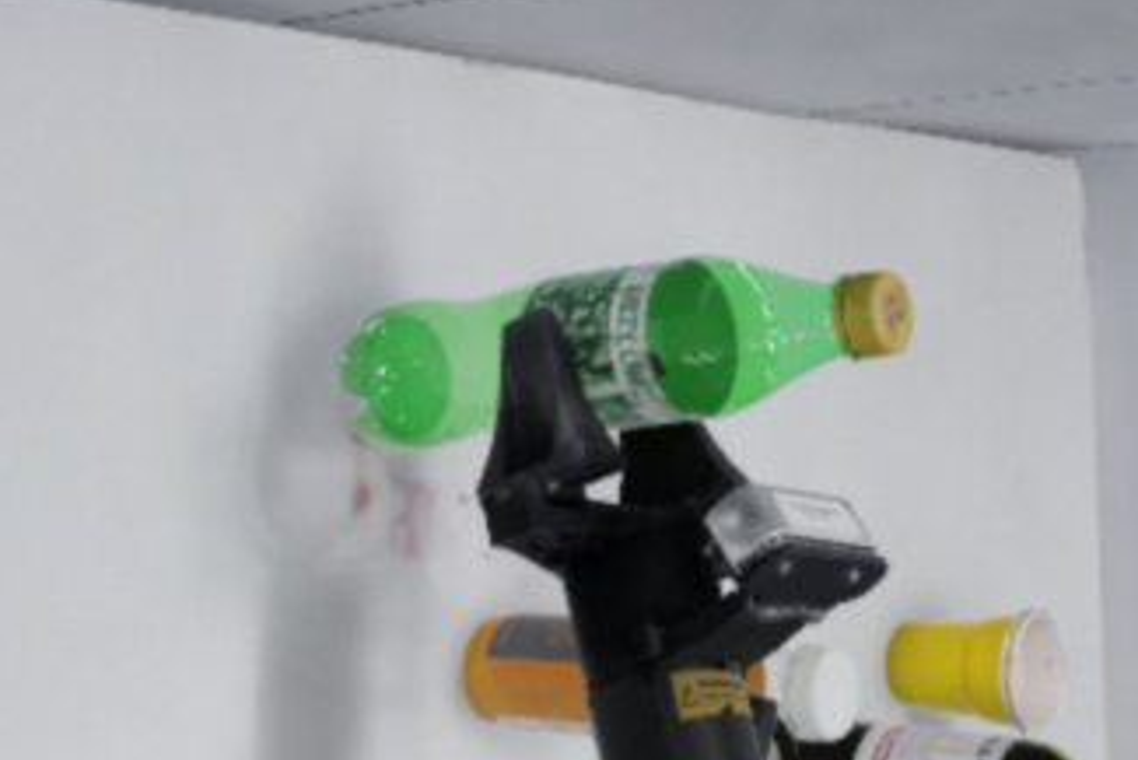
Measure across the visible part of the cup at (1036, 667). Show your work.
Actual span ≈ 7.3 cm
Edge pixels: (1036, 609), (1036, 734)
Span in pixels = 734 − 609 = 125 px
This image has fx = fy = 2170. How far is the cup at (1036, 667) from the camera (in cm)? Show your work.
Distance from the camera = focal length × actual span / span in pixels = 2170 × 7.3 / 125 = 126.7 cm
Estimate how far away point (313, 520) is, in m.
0.925
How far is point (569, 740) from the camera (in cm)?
105.7
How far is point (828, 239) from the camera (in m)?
1.279
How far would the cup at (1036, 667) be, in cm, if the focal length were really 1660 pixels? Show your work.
Distance from the camera = focal length × actual span / span in pixels = 1660 × 7.3 / 125 = 96.9 cm
